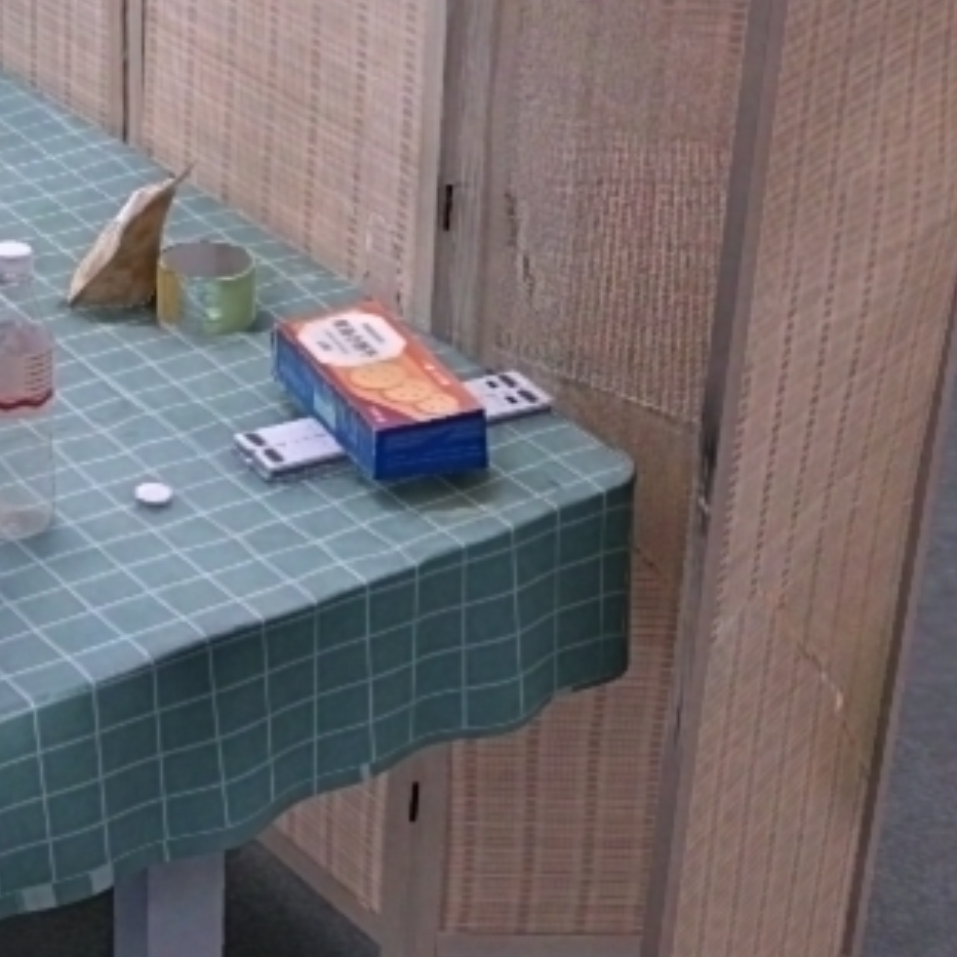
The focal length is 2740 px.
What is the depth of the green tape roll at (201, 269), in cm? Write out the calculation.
Real size: about 8.3 cm
Opposite edges: (156, 287), (254, 287)
Size in pixels = 254 - 156 = 98 px
Distance from the camera = focal length * real size / size in pixels = 2740 * 8.3 / 98 = 232.1 cm
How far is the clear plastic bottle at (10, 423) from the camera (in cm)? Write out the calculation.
Real size: about 19.2 cm
Opposite edges: (10, 286), (10, 538)
Size in pixels = 538 - 286 = 252 px
Distance from the camera = focal length * real size / size in pixels = 2740 * 19.2 / 252 = 208.8 cm
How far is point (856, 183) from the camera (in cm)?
211.1
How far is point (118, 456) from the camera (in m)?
2.164
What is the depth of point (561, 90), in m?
2.291
